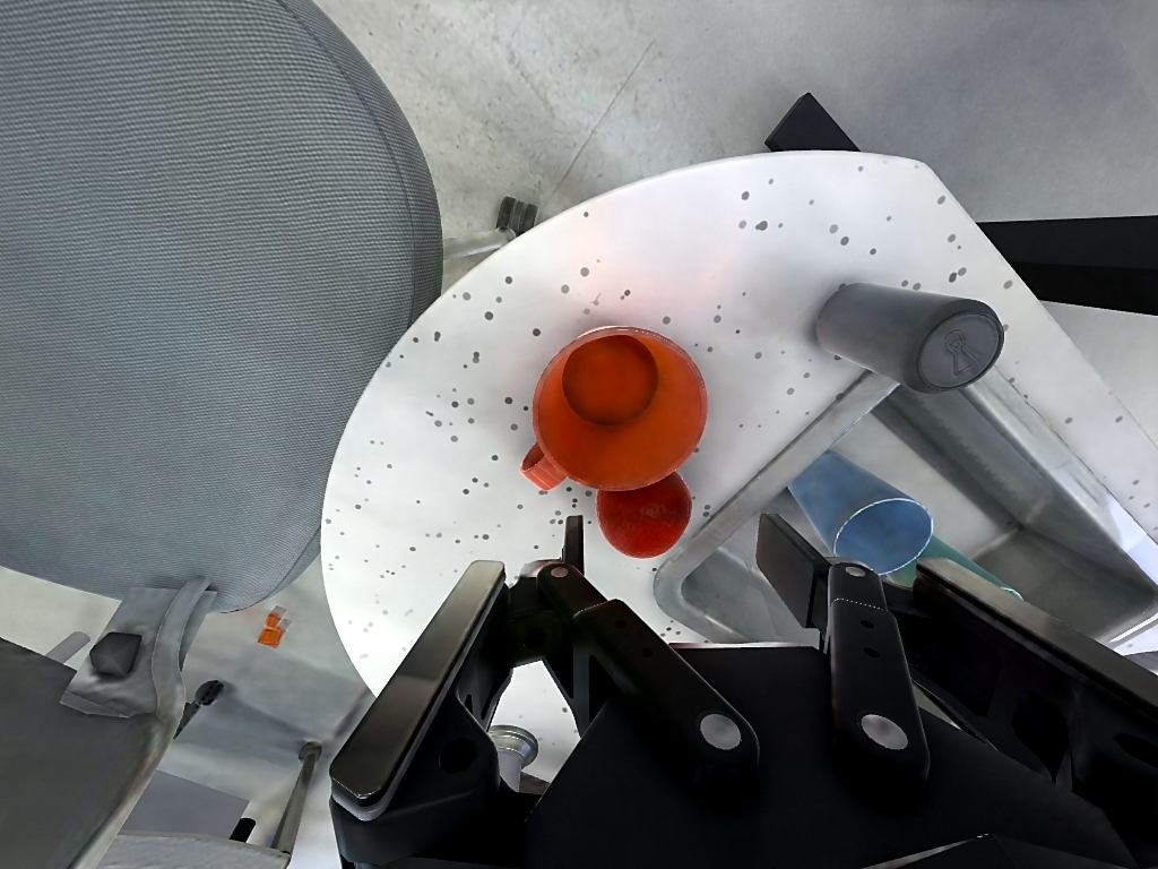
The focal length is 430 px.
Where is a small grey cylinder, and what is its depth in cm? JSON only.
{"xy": [933, 338], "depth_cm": 12.0}
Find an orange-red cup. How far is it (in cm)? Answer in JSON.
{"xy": [601, 426], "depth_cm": 18.4}
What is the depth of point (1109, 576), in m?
0.254
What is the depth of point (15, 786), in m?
0.235
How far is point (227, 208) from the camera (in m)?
0.231
